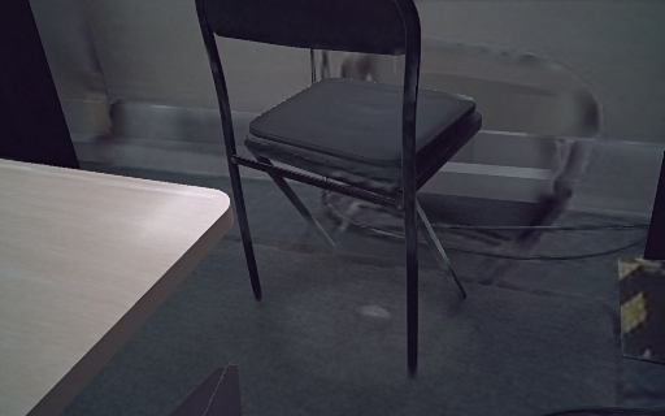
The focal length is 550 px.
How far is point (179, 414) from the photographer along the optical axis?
54mm

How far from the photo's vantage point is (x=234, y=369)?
0.064 metres

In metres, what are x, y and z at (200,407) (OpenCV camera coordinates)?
(-0.013, 0.020, 0.056)

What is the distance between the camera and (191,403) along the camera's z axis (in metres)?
0.056

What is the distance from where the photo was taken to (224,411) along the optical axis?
0.055 m

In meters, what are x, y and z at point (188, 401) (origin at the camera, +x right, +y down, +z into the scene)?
(-0.015, 0.020, 0.057)

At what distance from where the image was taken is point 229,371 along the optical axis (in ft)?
0.210

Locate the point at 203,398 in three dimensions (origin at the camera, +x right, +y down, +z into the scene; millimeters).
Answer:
(-14, 20, 58)

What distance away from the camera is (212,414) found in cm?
5.4

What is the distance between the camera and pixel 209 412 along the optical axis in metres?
0.054

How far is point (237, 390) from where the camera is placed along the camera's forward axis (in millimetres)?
59

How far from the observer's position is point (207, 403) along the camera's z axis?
56mm
